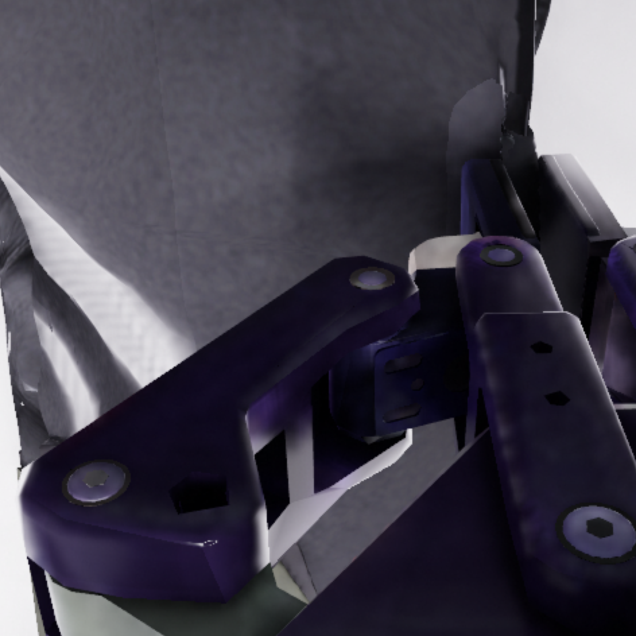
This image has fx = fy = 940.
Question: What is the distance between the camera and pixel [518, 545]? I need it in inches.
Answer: Depth: 3.2 inches.

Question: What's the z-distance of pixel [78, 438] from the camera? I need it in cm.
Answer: 9.6 centimeters, roughly.

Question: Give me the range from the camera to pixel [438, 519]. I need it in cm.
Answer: Pixel [438, 519] sits about 8.8 centimeters away.

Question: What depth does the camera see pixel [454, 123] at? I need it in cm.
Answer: Estimated at 17.3 centimeters.

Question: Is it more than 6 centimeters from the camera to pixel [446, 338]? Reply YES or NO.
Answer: YES

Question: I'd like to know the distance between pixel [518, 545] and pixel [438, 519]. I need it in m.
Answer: Straight line: 0.010 meters.

